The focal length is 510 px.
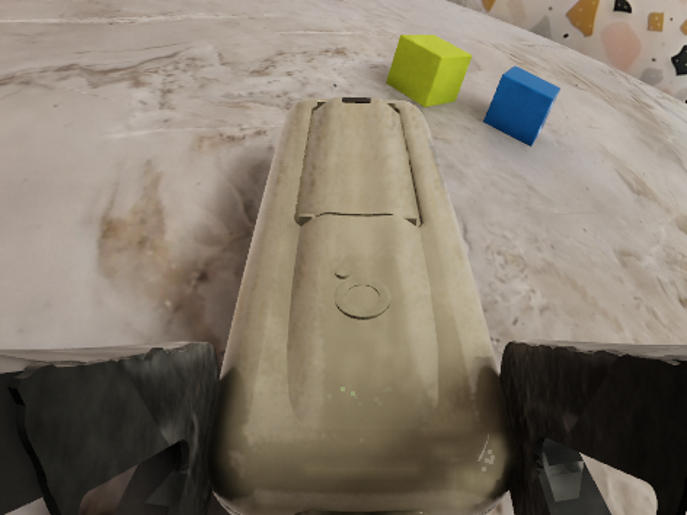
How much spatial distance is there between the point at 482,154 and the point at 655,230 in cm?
9.7

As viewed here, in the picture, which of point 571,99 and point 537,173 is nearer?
point 537,173

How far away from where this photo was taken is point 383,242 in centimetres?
9.4

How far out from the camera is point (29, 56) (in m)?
0.203

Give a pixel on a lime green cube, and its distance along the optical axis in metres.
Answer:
(419, 64), 0.244 metres

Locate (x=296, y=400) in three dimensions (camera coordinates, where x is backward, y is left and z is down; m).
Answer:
(-0.070, 0.007, 0.020)

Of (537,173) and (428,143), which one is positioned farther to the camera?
(537,173)

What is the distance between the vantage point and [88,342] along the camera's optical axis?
10.8 centimetres

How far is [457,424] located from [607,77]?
19.48 inches

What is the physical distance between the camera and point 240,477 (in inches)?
2.52

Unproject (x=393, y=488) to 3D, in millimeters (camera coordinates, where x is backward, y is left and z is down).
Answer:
(-64, -7, 31)

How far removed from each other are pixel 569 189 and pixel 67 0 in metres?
0.325

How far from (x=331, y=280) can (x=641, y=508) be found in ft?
0.338

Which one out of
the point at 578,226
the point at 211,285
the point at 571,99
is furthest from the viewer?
the point at 571,99

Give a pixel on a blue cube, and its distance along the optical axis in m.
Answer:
(524, 120), 0.244 m

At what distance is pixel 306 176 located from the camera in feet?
0.384

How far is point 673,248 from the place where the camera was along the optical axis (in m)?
0.210

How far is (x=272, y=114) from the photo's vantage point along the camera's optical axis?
0.209 m

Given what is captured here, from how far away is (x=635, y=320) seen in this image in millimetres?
162
